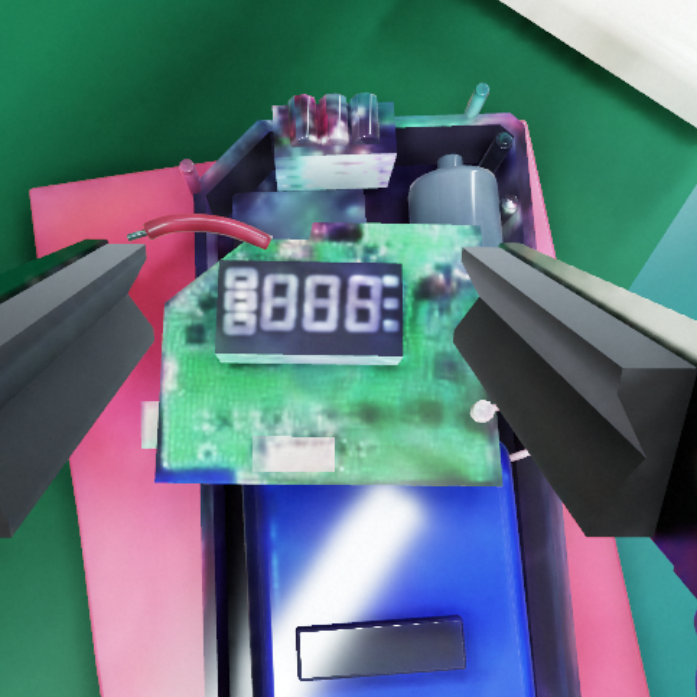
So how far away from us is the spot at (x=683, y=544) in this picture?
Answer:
63 millimeters
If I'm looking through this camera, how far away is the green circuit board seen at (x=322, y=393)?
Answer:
154 millimeters
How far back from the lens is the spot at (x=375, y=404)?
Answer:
155 millimeters
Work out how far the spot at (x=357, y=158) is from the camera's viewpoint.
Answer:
182 millimeters
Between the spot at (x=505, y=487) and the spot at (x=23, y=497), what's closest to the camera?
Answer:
the spot at (x=23, y=497)
